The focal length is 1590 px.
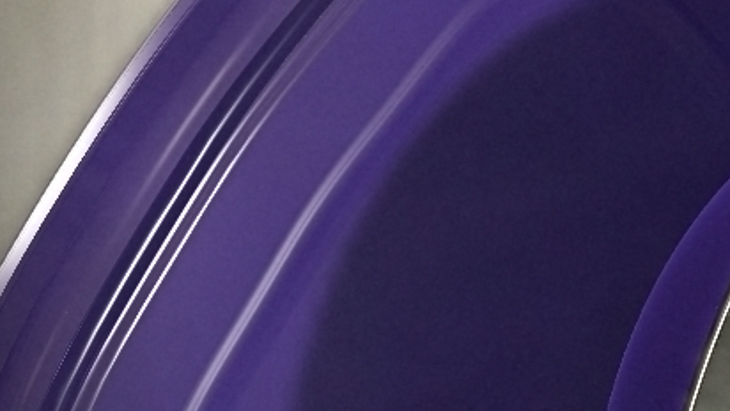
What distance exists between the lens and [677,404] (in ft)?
0.515

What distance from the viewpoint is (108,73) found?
0.176 metres

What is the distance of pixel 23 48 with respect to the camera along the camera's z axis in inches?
6.67

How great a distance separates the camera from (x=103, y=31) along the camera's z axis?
0.174 metres

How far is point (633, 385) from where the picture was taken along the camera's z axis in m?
0.173

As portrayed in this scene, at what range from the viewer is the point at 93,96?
6.88 inches
